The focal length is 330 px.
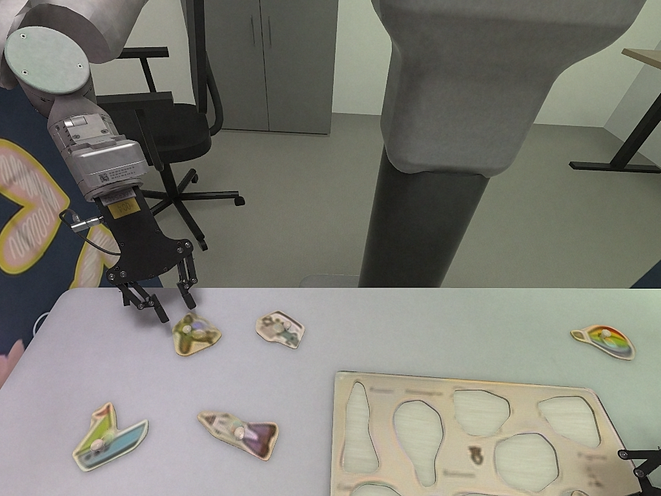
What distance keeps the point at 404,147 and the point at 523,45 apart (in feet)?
0.508

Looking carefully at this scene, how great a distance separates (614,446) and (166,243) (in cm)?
51.1

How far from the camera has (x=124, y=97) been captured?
1.032 metres

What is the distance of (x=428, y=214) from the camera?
484mm

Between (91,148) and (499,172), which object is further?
(499,172)

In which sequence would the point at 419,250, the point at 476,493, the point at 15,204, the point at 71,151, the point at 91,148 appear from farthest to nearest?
1. the point at 419,250
2. the point at 15,204
3. the point at 71,151
4. the point at 476,493
5. the point at 91,148

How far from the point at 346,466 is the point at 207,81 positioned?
145.0 cm

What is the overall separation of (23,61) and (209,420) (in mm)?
366

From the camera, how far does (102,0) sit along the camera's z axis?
1.120 ft

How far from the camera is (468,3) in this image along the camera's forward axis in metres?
0.296

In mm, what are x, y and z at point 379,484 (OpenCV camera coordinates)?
(44, 211, 291)

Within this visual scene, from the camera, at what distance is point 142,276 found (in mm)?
350

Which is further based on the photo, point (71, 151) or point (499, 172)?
point (499, 172)

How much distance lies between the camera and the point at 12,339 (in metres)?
0.340

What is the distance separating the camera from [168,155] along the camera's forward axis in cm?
124.9

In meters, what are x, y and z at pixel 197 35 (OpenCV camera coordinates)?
(-0.426, -0.678, 1.040)

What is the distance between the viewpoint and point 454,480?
0.972ft

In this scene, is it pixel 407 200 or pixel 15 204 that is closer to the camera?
pixel 15 204

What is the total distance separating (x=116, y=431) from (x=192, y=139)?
3.998ft

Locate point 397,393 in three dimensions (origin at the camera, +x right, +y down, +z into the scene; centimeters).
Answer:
(7.2, 15.7, 35.0)

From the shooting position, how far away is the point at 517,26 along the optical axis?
12.16 inches

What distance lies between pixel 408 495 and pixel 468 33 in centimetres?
43.2

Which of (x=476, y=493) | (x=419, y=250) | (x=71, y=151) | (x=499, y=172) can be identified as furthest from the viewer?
(x=419, y=250)
